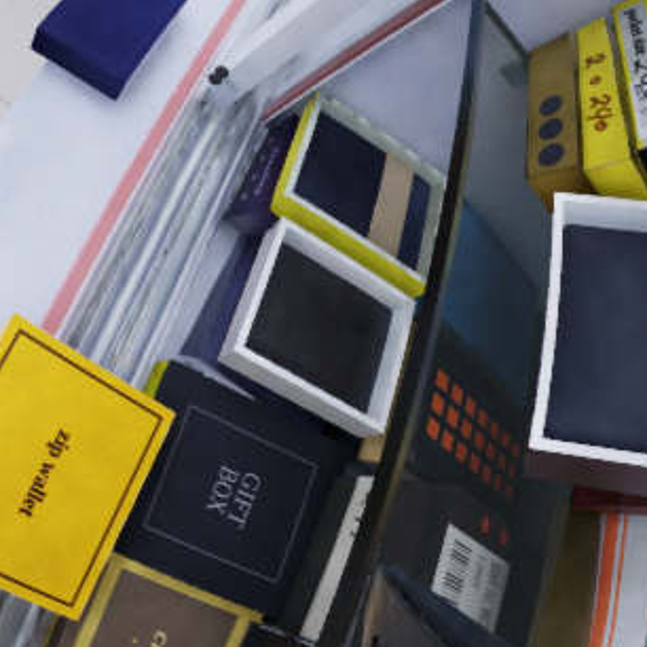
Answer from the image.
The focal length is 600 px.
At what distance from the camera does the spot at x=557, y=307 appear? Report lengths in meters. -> 0.246 m.
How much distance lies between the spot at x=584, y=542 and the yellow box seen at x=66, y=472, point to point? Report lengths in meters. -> 0.265 m.
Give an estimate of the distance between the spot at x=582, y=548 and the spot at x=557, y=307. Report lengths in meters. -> 0.123 m.
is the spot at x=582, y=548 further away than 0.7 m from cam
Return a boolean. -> False
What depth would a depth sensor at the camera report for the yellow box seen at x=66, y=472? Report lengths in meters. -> 0.277 m.
